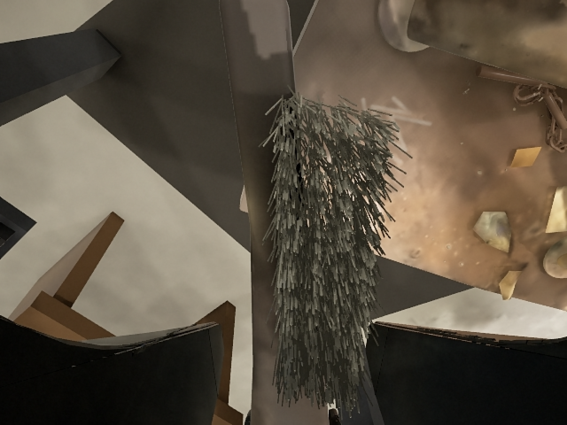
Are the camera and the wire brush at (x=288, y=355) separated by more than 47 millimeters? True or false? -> true
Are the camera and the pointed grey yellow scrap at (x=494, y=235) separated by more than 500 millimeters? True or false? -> false
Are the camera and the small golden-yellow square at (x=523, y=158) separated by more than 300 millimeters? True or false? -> false
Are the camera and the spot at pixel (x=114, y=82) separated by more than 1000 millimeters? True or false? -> false
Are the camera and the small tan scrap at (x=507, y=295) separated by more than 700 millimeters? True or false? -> false
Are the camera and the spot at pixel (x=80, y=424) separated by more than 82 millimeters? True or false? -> false
